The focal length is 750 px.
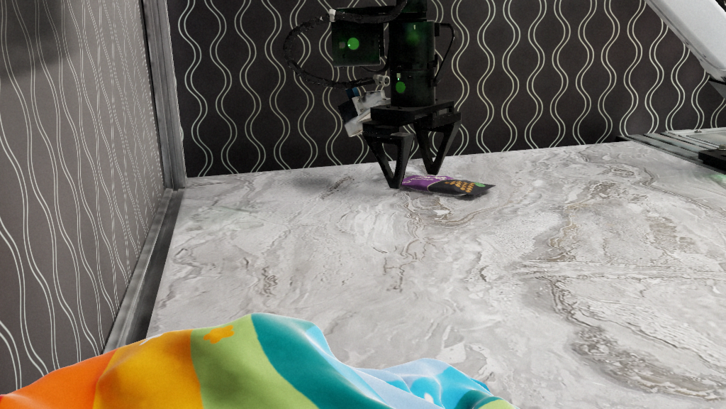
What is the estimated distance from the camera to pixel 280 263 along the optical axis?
0.730 metres

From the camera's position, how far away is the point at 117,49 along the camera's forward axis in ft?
2.862

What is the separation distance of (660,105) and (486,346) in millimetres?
860

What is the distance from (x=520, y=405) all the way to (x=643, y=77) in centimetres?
90.8

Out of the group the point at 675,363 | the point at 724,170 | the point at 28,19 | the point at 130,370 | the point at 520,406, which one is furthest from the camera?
the point at 724,170

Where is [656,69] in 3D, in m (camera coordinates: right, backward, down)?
(0.478, -1.226, -0.220)

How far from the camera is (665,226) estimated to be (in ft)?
2.562

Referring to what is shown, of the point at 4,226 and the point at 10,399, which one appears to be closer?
the point at 10,399

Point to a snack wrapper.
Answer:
(439,188)

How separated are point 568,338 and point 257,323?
28.3 centimetres

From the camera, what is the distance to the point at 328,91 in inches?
45.65

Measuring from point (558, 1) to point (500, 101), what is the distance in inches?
6.94

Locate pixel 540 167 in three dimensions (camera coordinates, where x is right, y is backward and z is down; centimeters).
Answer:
(24.9, -105.6, -5.1)

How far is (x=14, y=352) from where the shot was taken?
0.424m

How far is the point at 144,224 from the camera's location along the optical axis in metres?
0.917

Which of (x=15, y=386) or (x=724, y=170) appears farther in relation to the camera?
(x=724, y=170)

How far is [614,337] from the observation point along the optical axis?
54.3 cm

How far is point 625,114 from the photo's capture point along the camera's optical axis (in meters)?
1.246
